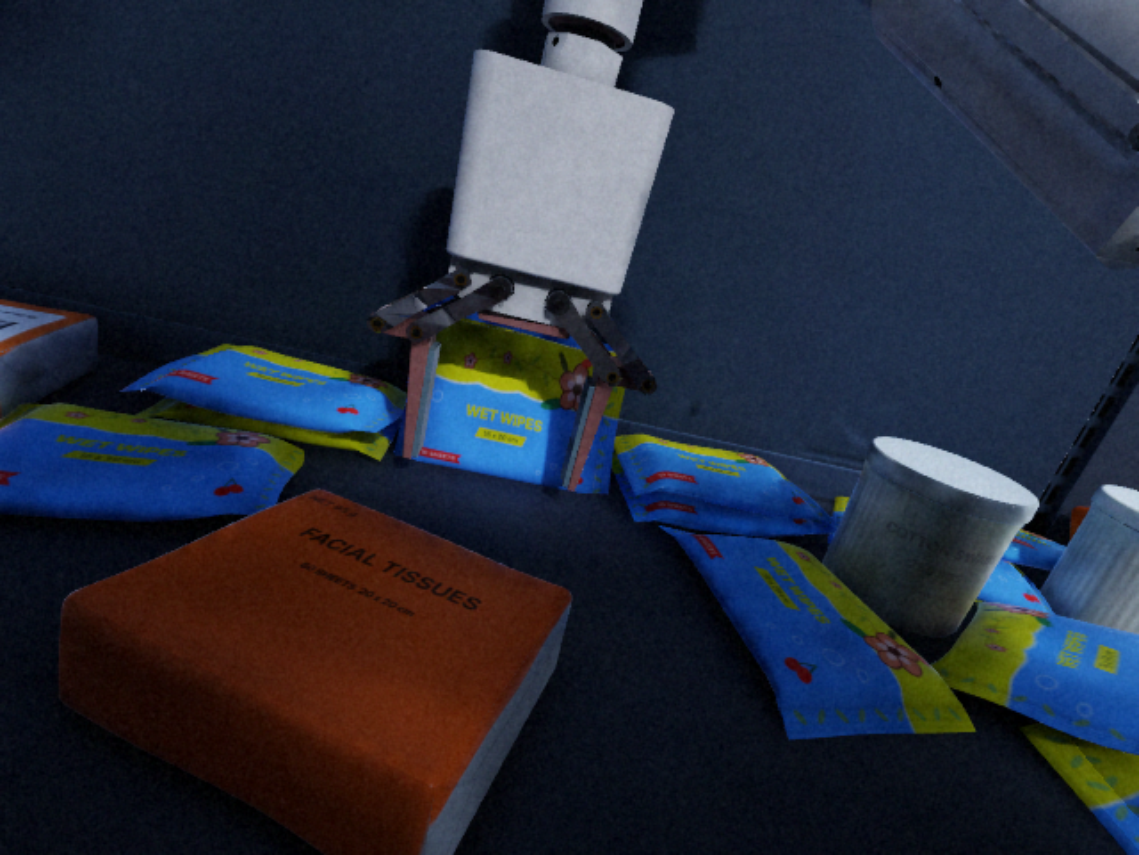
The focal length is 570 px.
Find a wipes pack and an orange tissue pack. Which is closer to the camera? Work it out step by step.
Wipes pack: at (771, 496), depth: about 34.7 cm
Orange tissue pack: at (262, 668), depth: about 13.1 cm
Comparison: 13.1 < 34.7
Closer to the camera: orange tissue pack
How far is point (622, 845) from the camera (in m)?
0.15
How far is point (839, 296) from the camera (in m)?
0.38
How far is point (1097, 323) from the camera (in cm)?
39.7
